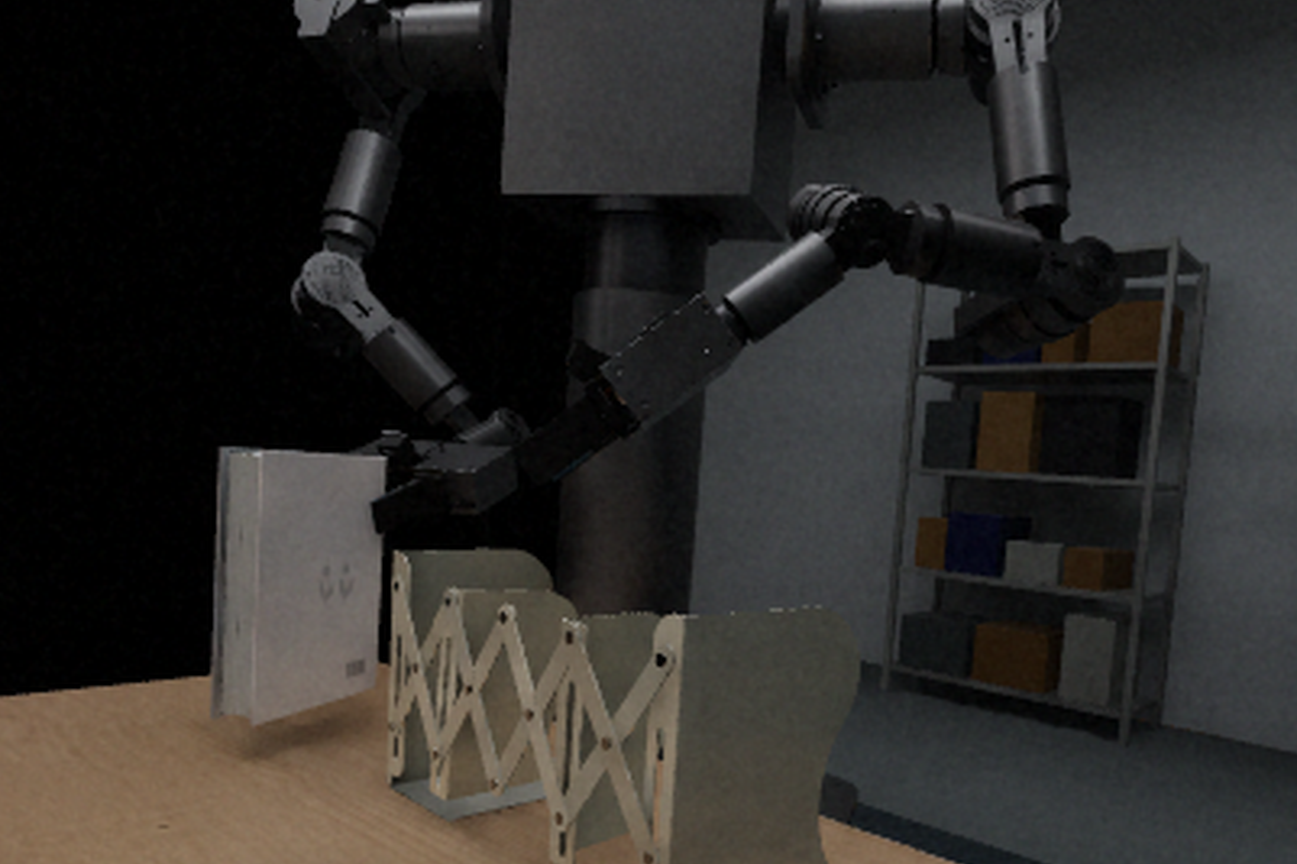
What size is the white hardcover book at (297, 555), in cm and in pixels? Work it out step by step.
True size ≈ 20.9 cm
Edge pixels: (293, 714), (301, 453)
Size in pixels = √((301 − 293)² + (714 − 453)²) = 261 px
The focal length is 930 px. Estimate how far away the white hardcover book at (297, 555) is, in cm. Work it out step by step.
Distance from the camera = focal length × true size / size in pixels = 930 × 20.9 / 261 = 74.5 cm
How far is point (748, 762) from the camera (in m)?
0.489
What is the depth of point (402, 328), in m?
1.049
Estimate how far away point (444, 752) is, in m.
0.596
